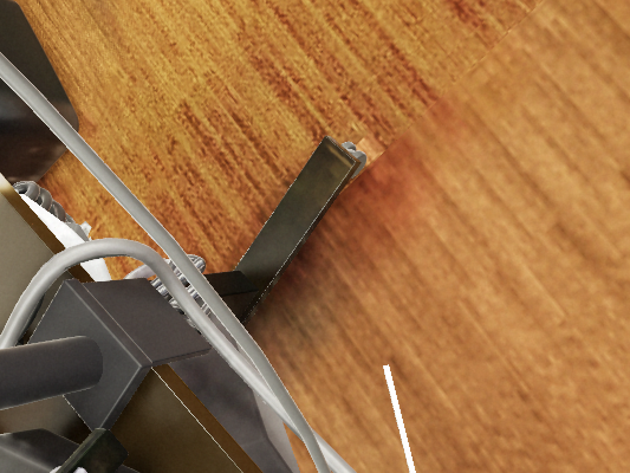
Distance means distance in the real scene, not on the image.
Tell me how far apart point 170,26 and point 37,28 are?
35.1cm

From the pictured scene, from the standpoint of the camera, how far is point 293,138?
1384 mm

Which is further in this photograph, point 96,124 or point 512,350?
point 96,124

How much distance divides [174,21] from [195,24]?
0.050 metres

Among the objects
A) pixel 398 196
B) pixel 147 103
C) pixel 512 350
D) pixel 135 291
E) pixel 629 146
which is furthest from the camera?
pixel 147 103

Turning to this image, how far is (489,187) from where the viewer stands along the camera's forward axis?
1222 mm

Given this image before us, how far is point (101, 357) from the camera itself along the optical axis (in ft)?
1.624

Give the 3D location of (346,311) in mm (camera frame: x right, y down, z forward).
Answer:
(52, 123, 1341)

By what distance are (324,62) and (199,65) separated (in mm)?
258

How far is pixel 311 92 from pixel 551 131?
40.3 centimetres

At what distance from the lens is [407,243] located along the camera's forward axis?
1288 mm

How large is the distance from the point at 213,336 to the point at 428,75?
802mm

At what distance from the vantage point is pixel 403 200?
1289mm

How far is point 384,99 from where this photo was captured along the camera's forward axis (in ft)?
4.272

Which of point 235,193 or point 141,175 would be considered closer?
point 235,193

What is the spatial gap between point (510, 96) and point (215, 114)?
53.0 centimetres

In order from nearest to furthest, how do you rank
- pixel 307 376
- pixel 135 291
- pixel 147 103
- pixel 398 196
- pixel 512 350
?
1. pixel 135 291
2. pixel 512 350
3. pixel 398 196
4. pixel 307 376
5. pixel 147 103

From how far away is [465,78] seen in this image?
4.062 feet

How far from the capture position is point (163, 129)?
59.82 inches

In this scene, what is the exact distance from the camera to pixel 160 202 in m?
1.526

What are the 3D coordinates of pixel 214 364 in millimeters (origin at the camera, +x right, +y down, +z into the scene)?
(-79, 101, 644)

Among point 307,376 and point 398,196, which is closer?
point 398,196

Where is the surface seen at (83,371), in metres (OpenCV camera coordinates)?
(-0.137, 0.080, 0.482)
